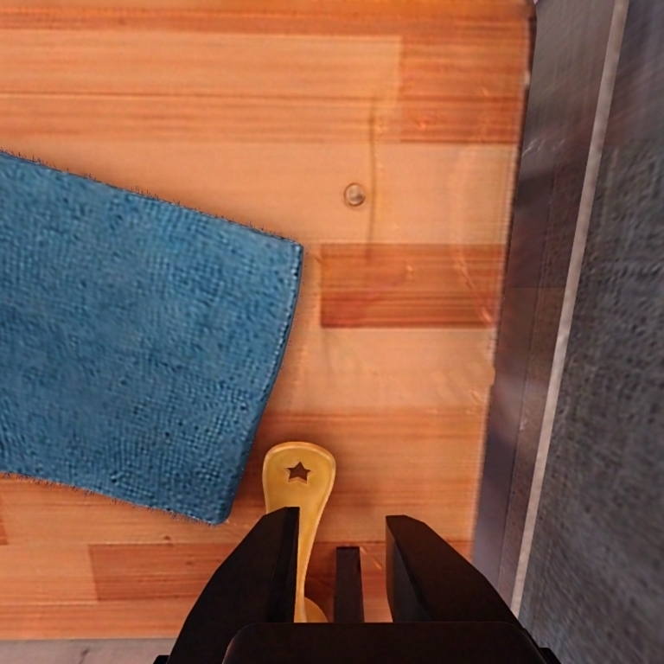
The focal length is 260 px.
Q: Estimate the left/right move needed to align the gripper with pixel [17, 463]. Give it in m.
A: Roughly 0.116 meters left.
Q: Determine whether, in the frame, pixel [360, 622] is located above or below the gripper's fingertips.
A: Pixel [360, 622] appears below the gripper's fingertips in the frame.
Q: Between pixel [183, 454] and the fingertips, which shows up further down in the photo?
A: The fingertips are further down in the photo.
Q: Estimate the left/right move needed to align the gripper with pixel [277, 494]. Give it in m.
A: Roughly 0.025 meters left.
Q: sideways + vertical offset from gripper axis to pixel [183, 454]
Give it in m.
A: Move 0.055 meters left and 0.026 meters up.
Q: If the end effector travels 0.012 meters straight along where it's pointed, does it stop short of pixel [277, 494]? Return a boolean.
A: True
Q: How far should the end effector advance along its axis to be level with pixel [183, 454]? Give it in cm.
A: Close to 1.0 centimeters.
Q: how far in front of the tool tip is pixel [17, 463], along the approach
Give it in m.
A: Roughly 0.013 meters.
